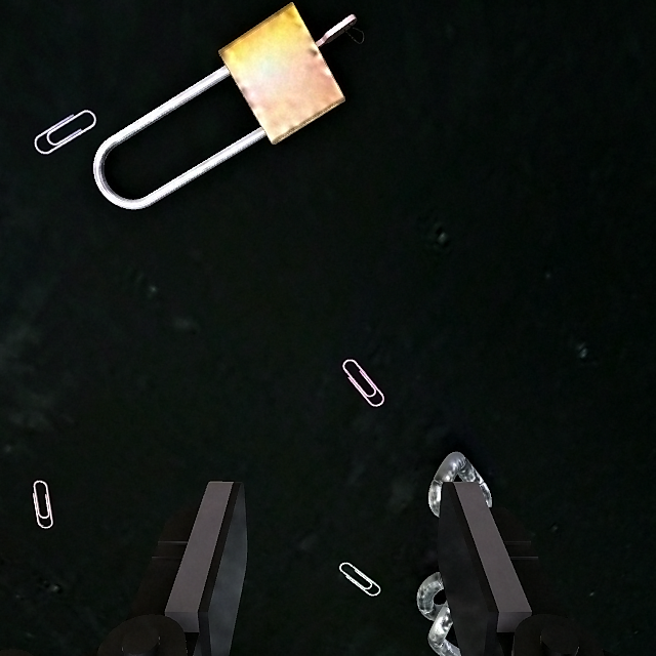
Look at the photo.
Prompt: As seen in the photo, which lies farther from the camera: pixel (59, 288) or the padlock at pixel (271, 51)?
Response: It would be pixel (59, 288).

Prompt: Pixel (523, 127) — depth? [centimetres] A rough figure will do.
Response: 25 centimetres from the camera.

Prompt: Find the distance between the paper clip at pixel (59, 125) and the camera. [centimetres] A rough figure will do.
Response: The depth is 24 centimetres.

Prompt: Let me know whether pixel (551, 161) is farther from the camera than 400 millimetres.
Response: No.

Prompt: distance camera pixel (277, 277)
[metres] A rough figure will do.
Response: 0.27 metres from the camera.

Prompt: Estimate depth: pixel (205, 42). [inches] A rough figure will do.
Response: Looks like 9 inches.

